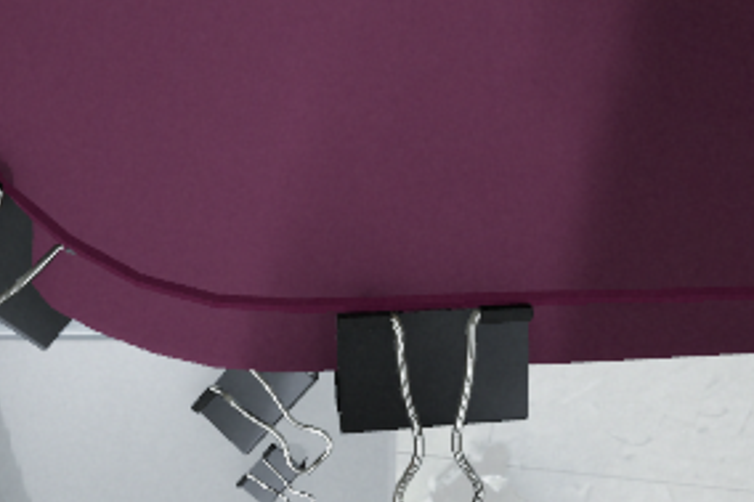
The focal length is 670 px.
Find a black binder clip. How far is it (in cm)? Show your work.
Location: (457, 381)
Endpoints: (337, 413), (527, 413)
Size in the image = 527 − 337 = 190 px
Real size ≈ 2.1 cm
Depth = focal length × real size ÷ size in the image = 670 × 2.1 ÷ 190 = 7.4 cm
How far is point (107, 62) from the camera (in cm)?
6.9
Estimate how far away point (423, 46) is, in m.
0.070
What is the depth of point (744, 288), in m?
0.074
